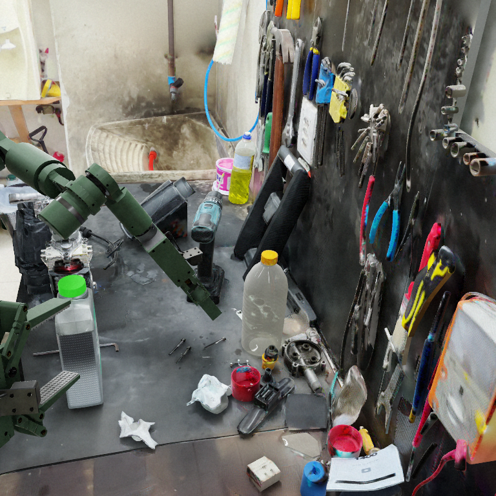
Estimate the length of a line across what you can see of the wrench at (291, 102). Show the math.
Physical span ≈ 21.4 cm
Edge pixels: (289, 147), (295, 43)
Span in the image = √((295 - 289)² + (147 - 43)²) = 104 px
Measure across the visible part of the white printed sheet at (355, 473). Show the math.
Physical span ≈ 10.6 cm
Edge pixels: (328, 480), (401, 463)
Span in the image = √((401 - 328)² + (480 - 463)²) = 75 px
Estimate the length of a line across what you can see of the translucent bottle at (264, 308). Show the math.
Physical span ≈ 8.0 cm
Edge pixels: (242, 306), (285, 311)
Span in the image = √((285 - 242)² + (311 - 306)²) = 43 px
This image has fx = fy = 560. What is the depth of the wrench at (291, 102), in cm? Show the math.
Distance from the camera = focal length × physical span / span in the image = 560 × 21.4 / 104 = 115.2 cm
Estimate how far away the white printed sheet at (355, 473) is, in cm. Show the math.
Distance from the camera = focal length × physical span / span in the image = 560 × 10.6 / 75 = 79.1 cm
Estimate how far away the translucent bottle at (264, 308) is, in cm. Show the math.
Distance from the camera = focal length × physical span / span in the image = 560 × 8.0 / 43 = 104.2 cm
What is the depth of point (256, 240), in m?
1.344
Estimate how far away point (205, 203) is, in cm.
117.3
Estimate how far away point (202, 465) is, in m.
0.872
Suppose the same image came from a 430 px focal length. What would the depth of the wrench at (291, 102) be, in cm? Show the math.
Distance from the camera = focal length × physical span / span in the image = 430 × 21.4 / 104 = 88.5 cm
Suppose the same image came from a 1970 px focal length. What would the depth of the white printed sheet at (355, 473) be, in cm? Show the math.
Distance from the camera = focal length × physical span / span in the image = 1970 × 10.6 / 75 = 278.4 cm
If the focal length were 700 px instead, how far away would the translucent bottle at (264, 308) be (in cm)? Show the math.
Distance from the camera = focal length × physical span / span in the image = 700 × 8.0 / 43 = 130.2 cm
